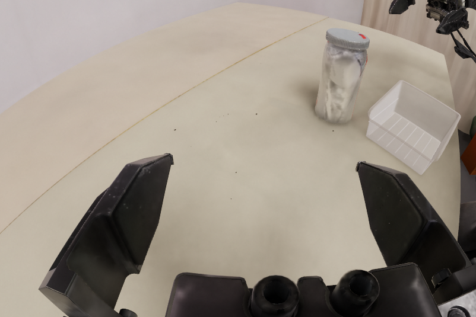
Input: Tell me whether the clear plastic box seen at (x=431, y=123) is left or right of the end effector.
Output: I'm going with right.
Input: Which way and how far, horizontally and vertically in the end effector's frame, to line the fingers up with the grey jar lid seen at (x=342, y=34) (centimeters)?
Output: It's 8.8 centimeters right and 5.5 centimeters up.
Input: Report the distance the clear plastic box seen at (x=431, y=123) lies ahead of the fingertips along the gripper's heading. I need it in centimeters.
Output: 16.2 centimeters ahead.
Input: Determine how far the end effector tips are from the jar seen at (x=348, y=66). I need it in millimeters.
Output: About 186 millimeters from the jar seen at (x=348, y=66).
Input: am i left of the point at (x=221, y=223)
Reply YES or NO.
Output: NO
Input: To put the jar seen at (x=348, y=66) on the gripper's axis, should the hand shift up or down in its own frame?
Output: Move the gripper up.
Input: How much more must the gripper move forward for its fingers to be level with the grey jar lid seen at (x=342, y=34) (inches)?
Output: About 6.7 inches along the axis.
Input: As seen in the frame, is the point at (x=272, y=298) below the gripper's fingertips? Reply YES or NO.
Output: YES.
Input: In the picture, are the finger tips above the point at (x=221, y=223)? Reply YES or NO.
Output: YES.
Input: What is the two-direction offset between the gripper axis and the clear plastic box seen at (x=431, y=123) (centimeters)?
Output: Move 23.6 centimeters right and 4.2 centimeters down.
